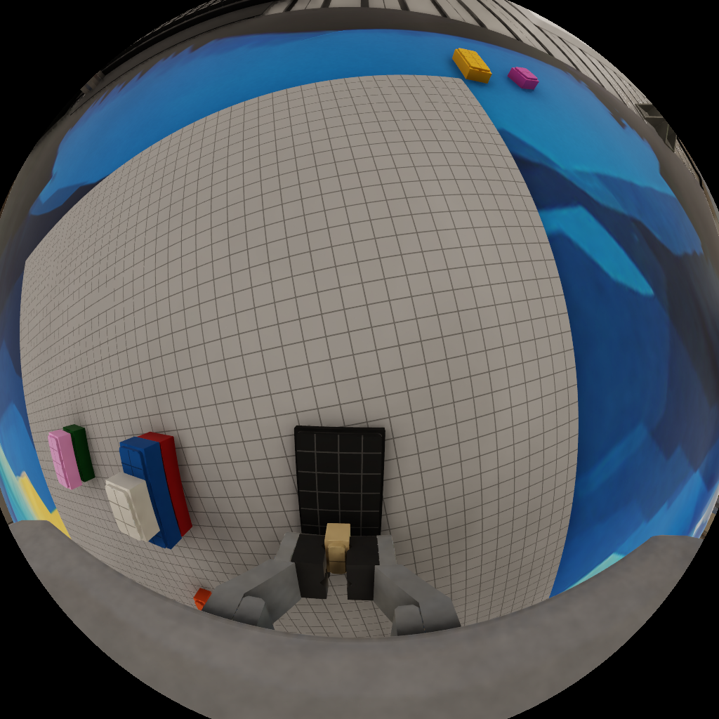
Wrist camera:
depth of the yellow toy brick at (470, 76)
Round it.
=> Maybe 9 cm.
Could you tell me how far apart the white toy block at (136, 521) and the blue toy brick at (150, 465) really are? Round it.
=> About 2 cm, straight-line.
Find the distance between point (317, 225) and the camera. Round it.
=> It's roughly 9 cm from the lens.
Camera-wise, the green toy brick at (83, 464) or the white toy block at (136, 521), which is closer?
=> That's the white toy block.
